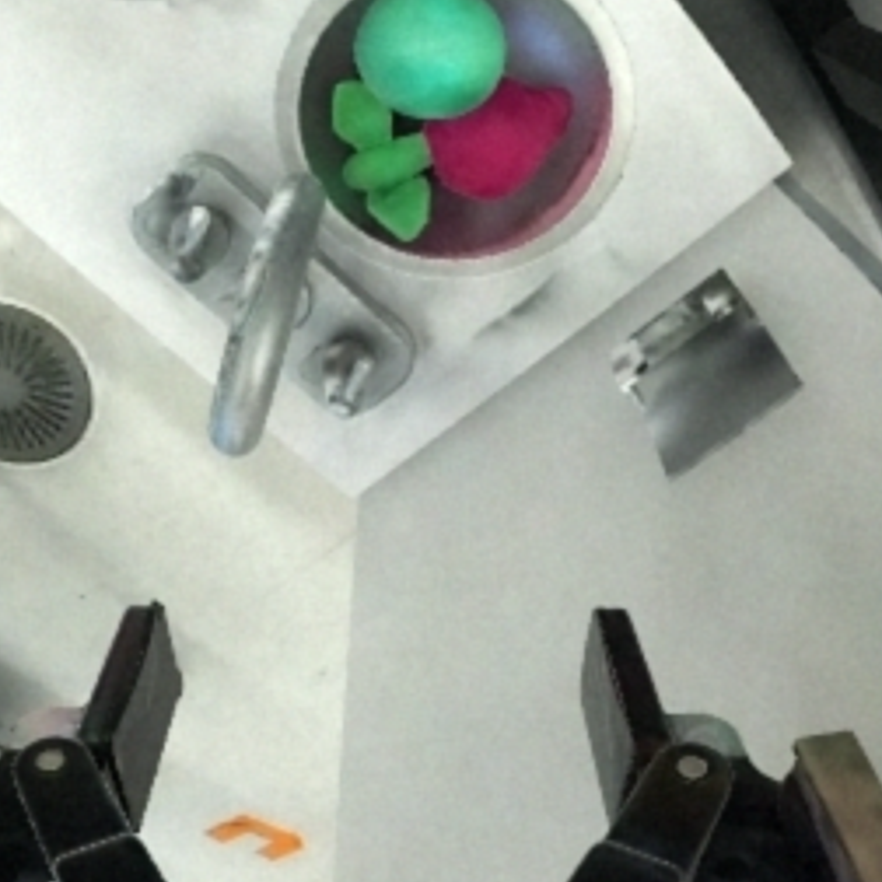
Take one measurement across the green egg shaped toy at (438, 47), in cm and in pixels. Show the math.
Physical size ≈ 6.5 cm
Edge pixels: (353, 47), (504, 47)
Apparent size = 504 - 353 = 151 px
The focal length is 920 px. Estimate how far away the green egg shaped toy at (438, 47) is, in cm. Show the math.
Distance = focal length · physical size / apparent size = 920 · 6.5 / 151 = 39.6 cm
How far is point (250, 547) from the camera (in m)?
1.136
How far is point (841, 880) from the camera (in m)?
0.093
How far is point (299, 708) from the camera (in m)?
1.311
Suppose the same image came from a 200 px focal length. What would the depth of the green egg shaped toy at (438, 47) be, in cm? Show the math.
Distance = focal length · physical size / apparent size = 200 · 6.5 / 151 = 8.6 cm
